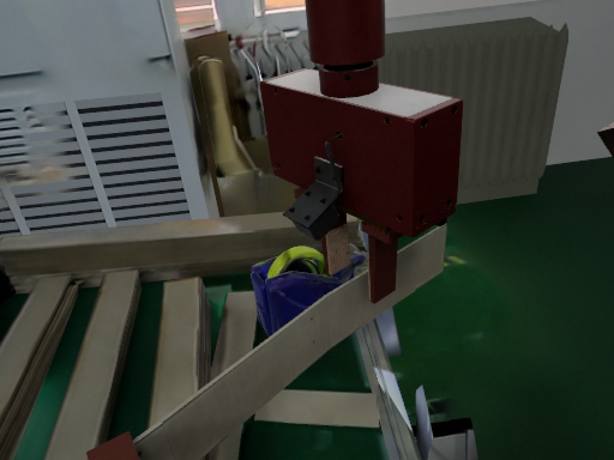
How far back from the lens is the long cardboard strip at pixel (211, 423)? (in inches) 12.9
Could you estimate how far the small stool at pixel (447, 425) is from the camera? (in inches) 47.9
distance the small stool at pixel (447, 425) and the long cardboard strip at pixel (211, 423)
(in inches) 40.7
